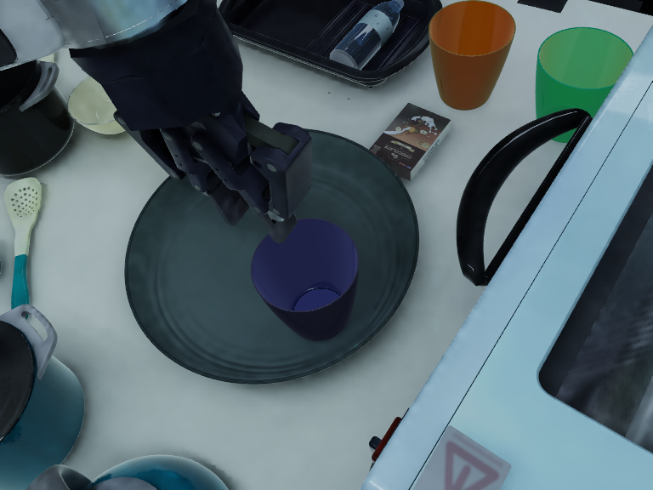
depth check: the skimmer located at column 25, row 222 beyond the teal pot located at column 61, row 400?
Answer:
yes
How far back from the lens is the small brown food box located at column 408, row 139?
Answer:
556 millimetres
how far away is the water bottle located at column 362, row 48 from the camera in this shot
Answer:
609 millimetres
How much larger is the depth of the orange cup located at column 471, row 34 than that of the spot at column 542, row 229?
Answer:
304 millimetres
how far the spot at column 2, row 401 from the teal pot located at column 61, row 400
Answer:
49 millimetres
In terms of distance to the camera, which is greater: the blue cup located at column 321, row 255 or the spot at column 2, row 401?
Answer:
the blue cup located at column 321, row 255
The spot at column 542, row 229 and the orange cup located at column 471, row 34: distance?
Answer:
368 millimetres
